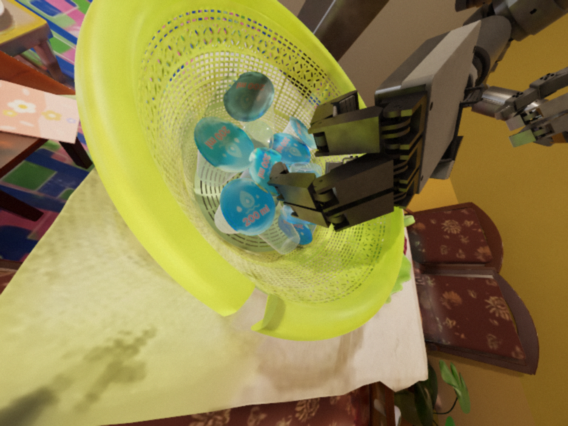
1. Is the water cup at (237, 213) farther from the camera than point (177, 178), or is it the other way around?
Of the water cup at (237, 213) and point (177, 178), the one with the larger depth is the water cup at (237, 213).
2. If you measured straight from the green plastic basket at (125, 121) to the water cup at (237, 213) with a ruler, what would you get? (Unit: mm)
From the green plastic basket at (125, 121) to the water cup at (237, 213) it is 121 mm.
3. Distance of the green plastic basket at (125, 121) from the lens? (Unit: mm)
In this image, the depth of the green plastic basket at (125, 121) is roughly 75 mm.
